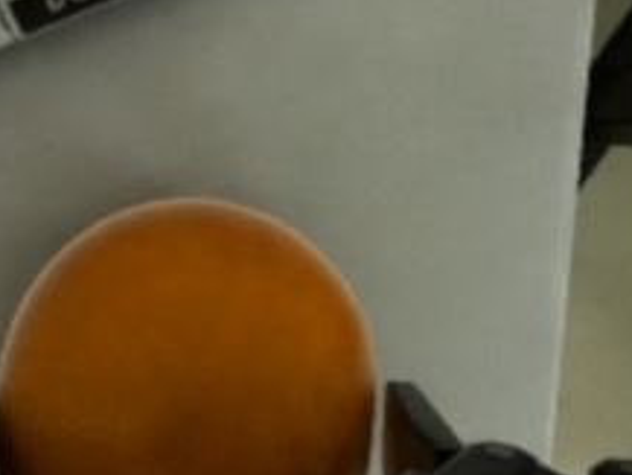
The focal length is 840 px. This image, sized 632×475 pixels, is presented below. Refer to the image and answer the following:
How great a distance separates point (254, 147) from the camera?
0.216 metres

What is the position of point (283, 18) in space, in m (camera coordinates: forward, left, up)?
(0.212, 0.009, 0.056)

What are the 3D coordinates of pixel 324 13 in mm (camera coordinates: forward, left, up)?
(214, -1, 58)

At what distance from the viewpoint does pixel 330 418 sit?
152mm

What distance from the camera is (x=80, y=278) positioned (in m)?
0.153

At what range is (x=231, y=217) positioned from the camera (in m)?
0.166

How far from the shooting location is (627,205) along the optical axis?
3.875 feet

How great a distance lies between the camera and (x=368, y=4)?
216 millimetres

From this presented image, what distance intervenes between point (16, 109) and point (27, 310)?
0.067 m

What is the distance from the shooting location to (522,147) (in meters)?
0.230

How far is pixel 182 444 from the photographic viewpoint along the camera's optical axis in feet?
0.455

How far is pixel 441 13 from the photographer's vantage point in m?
0.220

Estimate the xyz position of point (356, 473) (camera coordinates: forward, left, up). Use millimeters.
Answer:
(166, -6, -44)
